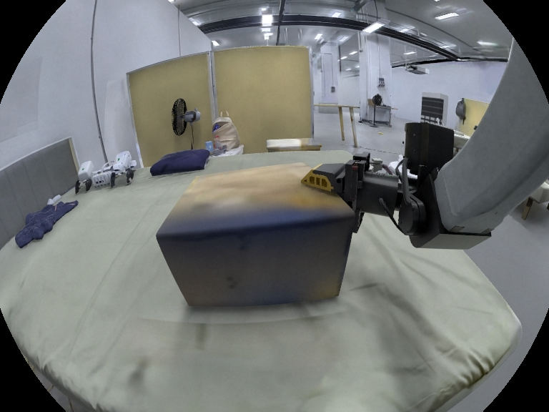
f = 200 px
The folded dark navy garment @ 179,163 appears at a camera distance of 91 cm.
The vector from the brown container @ 228,230 to the navy shirt @ 46,214 has a length of 116 cm.
The range from the camera to the navy shirt @ 46,214 is 55 cm.
The distance between the camera and the brown container @ 228,230 comes out to 21 cm.
Measured from the camera, the surface at 150,229 sits behind the surface at 419,162 by 29 cm.
